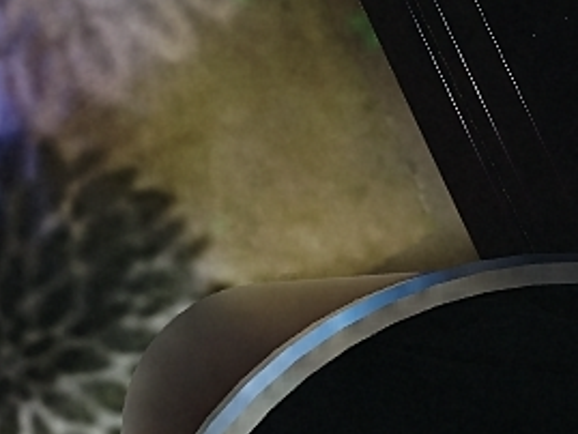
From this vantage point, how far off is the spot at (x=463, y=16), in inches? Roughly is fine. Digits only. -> 15
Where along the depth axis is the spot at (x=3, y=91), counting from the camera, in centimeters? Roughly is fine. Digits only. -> 35
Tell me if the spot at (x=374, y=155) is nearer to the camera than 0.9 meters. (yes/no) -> yes
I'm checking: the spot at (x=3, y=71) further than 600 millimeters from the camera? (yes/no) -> no
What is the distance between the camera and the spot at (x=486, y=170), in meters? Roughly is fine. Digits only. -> 0.41
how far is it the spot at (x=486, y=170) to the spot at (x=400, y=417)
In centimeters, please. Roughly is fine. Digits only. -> 19
